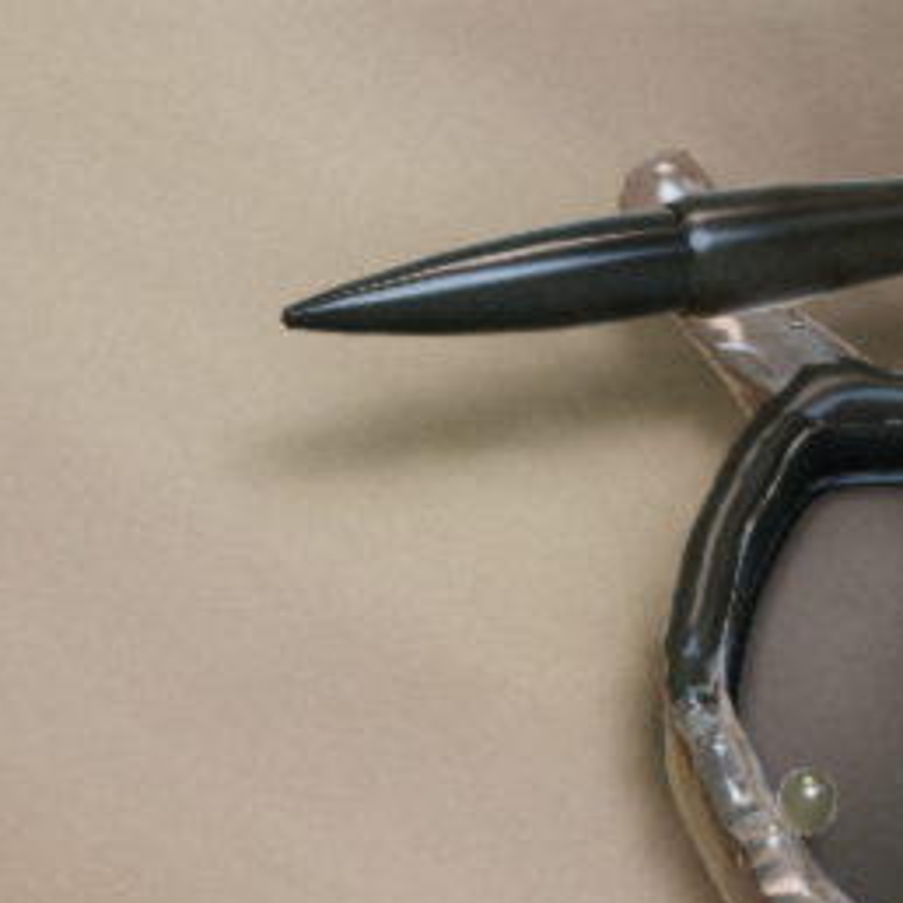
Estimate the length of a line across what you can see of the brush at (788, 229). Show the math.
True span: about 1.1 cm
Edge pixels: (780, 182), (801, 300)
Apparent span = sqrt((801 - 780)^2 + (300 - 182)^2) = 120 px
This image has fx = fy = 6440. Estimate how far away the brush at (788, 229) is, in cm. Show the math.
Depth = focal length * true span / apparent span = 6440 * 1.1 / 120 = 59.0 cm
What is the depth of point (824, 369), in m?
0.592
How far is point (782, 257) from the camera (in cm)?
59.1
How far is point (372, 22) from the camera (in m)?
0.635
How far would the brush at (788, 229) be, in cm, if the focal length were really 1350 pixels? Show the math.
Depth = focal length * true span / apparent span = 1350 * 1.1 / 120 = 12.4 cm
